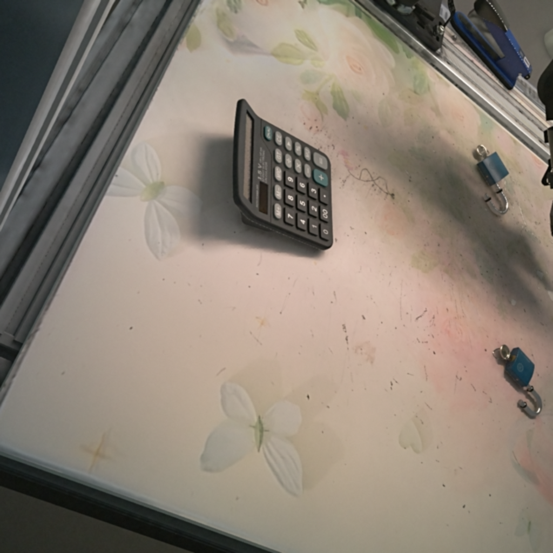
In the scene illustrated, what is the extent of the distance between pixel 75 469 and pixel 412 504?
34.0cm

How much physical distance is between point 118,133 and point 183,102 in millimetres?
75

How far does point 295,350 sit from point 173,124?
0.254 m

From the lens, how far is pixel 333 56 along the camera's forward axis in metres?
0.773

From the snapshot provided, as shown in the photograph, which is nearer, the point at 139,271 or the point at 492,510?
the point at 139,271

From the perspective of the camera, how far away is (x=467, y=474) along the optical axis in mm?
660

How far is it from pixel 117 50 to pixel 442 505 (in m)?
0.589

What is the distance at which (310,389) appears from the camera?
58.1cm

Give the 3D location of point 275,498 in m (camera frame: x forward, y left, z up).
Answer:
(0.522, 0.001, -0.193)

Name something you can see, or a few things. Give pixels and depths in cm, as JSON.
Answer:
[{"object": "blue padlock", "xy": [522, 371], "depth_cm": 75.3}, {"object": "blue stapler", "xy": [485, 19], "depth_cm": 94.0}, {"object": "black calculator", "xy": [297, 177], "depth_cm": 63.3}]

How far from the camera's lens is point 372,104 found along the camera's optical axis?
785mm

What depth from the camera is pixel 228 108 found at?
0.642 meters

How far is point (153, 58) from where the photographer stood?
63.9 centimetres

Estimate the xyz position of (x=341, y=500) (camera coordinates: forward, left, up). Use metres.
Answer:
(0.558, -0.061, -0.209)

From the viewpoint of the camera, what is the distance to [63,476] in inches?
17.54

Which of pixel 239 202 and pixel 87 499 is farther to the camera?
pixel 239 202

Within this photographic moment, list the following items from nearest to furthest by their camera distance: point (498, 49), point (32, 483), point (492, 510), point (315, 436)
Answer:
point (32, 483) < point (315, 436) < point (492, 510) < point (498, 49)

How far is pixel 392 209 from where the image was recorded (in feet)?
2.422
